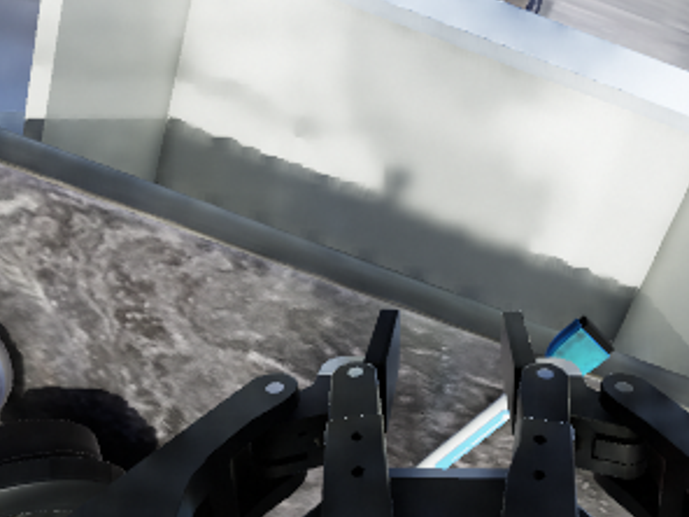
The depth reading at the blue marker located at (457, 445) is 22.8 cm.
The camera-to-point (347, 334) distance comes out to 23.7 cm.
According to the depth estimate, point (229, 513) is 11.7 cm from the camera.
